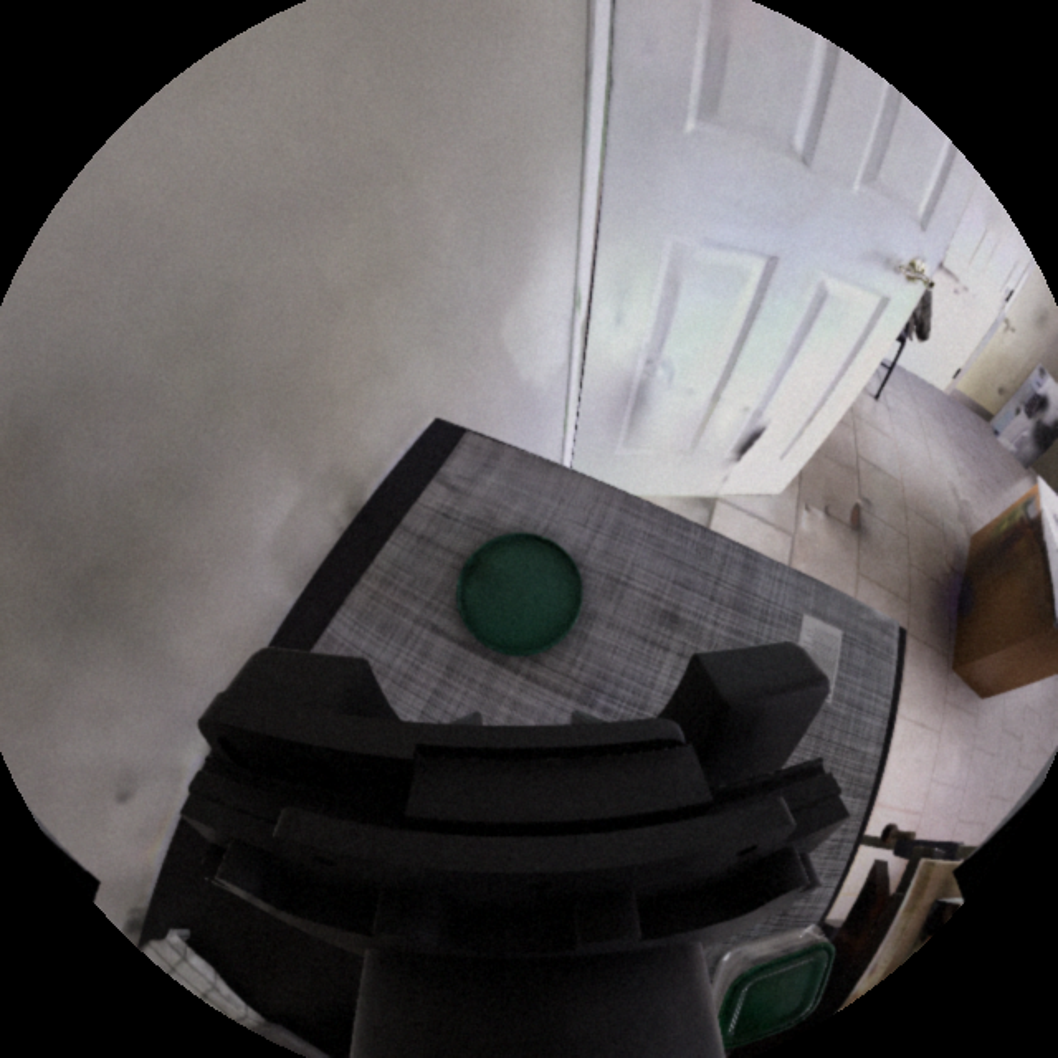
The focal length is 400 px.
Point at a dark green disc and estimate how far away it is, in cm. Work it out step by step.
Position in the image: (511, 574)
Opposite edges: (476, 638), (563, 550)
Size in pixels = sqrt((563 - 476)^2 + (638 - 550)^2) = 124 px
Real size: about 8.7 cm
Depth = focal length * real size / size in pixels = 400 * 8.7 / 124 = 28.1 cm
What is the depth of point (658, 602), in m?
0.266
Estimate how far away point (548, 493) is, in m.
0.309
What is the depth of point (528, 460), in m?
0.324
